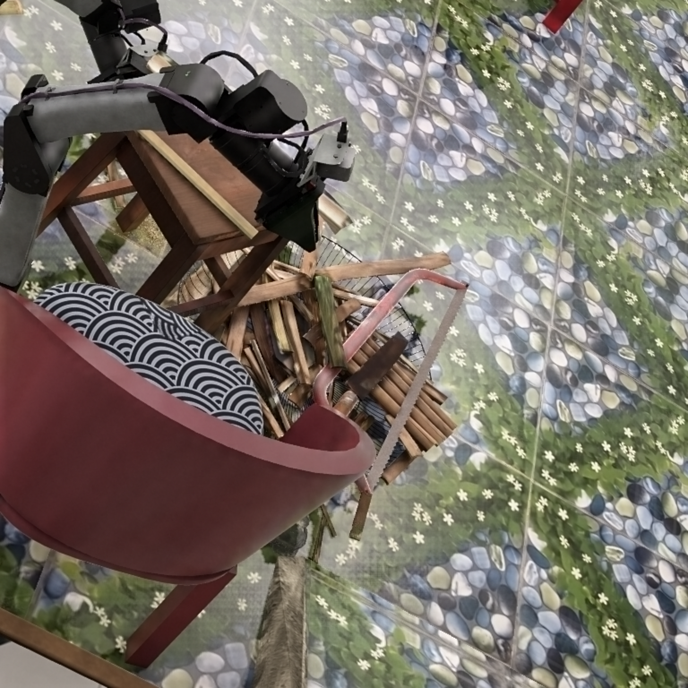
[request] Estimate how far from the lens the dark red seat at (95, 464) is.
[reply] 1.67 m.
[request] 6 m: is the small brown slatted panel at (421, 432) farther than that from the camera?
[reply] No.
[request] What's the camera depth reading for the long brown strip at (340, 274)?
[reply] 2.69 m.
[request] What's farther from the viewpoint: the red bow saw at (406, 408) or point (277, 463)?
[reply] The red bow saw at (406, 408).
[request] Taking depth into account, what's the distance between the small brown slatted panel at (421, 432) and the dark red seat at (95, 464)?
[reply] 1.00 m.
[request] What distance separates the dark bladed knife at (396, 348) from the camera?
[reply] 2.66 m.
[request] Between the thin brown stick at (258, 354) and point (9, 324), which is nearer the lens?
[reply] Point (9, 324).
